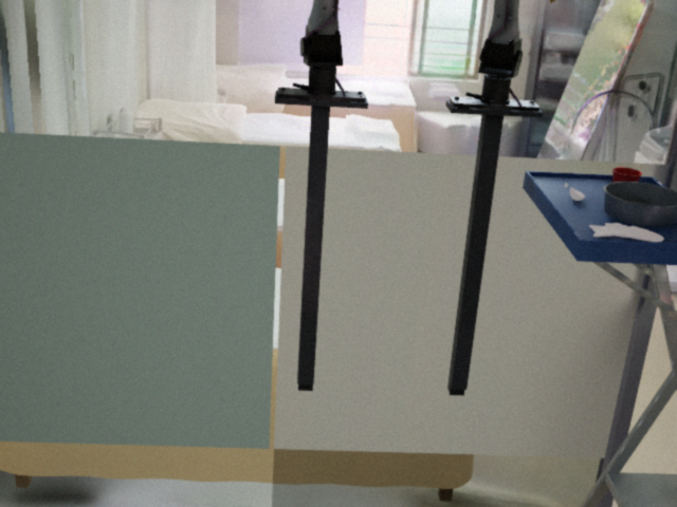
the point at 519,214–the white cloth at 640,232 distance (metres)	0.70
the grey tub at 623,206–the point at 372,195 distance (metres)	0.79
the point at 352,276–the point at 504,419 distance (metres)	0.72
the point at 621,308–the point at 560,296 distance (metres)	0.20
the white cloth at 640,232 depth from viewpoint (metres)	1.85
